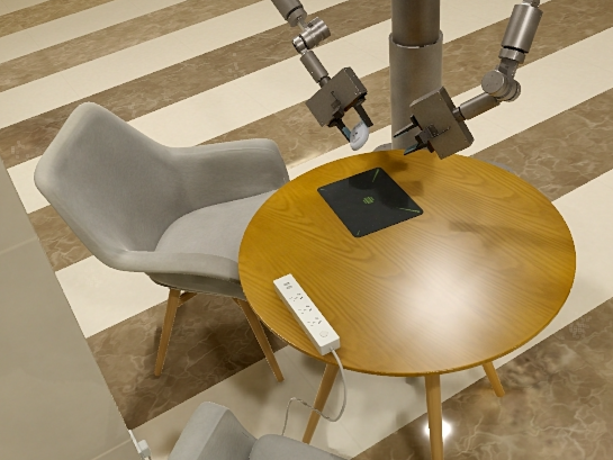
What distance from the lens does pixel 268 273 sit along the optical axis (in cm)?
170.7

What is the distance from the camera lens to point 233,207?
7.912 feet

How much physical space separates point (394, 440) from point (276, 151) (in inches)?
40.83

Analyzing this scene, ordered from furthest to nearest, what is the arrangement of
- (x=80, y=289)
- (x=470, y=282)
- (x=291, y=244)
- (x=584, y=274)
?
(x=80, y=289), (x=584, y=274), (x=291, y=244), (x=470, y=282)

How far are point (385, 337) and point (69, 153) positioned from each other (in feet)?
3.780

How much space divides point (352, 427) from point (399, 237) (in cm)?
77.1

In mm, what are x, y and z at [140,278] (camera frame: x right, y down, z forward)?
(-694, 201, 2870)

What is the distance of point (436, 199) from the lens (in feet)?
6.108

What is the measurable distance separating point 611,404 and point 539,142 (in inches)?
58.56

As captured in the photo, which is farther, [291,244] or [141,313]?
[141,313]

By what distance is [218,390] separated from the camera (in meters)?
2.385

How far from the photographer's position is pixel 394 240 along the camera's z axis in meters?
1.755

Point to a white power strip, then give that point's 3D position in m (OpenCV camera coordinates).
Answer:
[296, 307], at (-0.023, 0.175, 1.564)

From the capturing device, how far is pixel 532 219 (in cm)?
176.0

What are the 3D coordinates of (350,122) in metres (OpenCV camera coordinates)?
(0.229, -0.565, 3.637)

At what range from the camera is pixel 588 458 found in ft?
6.764

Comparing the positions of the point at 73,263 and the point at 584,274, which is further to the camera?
the point at 73,263

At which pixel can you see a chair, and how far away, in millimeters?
(162, 187), 2413 millimeters

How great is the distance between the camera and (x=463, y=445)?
6.995 feet
